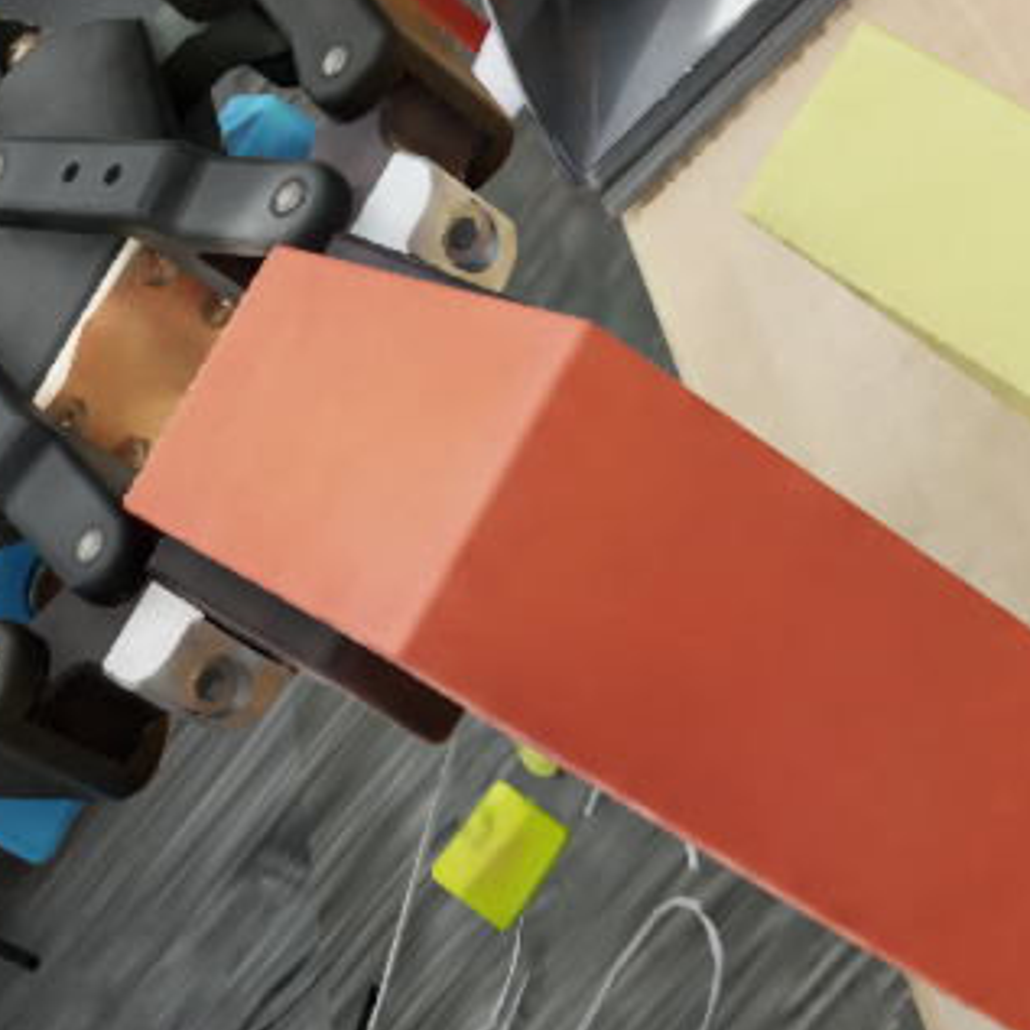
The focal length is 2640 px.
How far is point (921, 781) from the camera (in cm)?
26.5
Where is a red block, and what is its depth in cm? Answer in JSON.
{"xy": [804, 677], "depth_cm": 25.8}
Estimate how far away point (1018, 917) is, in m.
0.271
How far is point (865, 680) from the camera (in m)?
0.261
